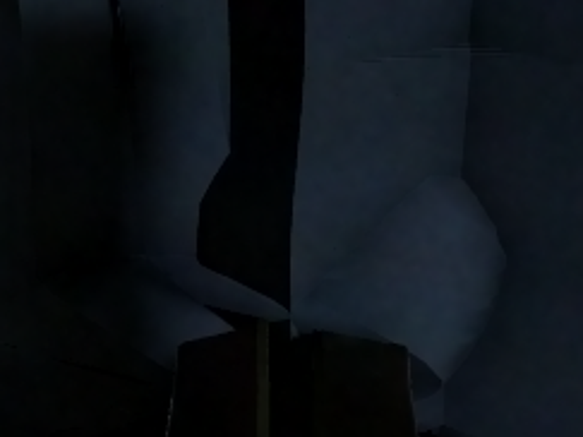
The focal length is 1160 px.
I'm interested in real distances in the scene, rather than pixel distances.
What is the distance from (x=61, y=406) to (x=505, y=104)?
0.143ft

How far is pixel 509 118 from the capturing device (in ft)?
0.289

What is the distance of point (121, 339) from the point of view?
8.9 cm

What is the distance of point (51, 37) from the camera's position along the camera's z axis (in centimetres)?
8.3

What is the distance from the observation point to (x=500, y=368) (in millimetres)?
99

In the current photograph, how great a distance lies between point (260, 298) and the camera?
9.2 centimetres

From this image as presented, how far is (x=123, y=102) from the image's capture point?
90 millimetres

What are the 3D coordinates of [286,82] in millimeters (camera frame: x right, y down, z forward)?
(0, -10, 83)

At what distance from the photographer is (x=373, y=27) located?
84 mm

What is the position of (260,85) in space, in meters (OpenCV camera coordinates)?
(-0.002, -0.010, 0.084)

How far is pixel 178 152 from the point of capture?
3.54 inches

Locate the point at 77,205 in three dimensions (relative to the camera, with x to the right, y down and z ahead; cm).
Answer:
(-1.7, -0.1, 9.1)

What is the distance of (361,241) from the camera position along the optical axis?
0.091m

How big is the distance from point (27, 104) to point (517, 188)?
0.038m
